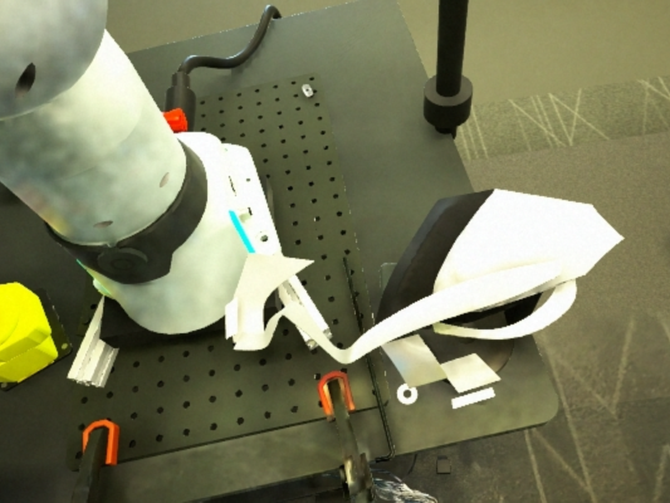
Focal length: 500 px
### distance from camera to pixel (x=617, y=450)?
approximately 113.7 cm

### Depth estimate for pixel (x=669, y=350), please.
approximately 123.1 cm

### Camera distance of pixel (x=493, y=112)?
approximately 171.7 cm

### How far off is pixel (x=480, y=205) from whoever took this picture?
approximately 40.3 cm

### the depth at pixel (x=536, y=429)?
approximately 118.4 cm

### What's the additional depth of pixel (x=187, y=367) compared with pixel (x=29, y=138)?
approximately 21.3 cm

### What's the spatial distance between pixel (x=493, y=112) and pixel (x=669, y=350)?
approximately 92.2 cm

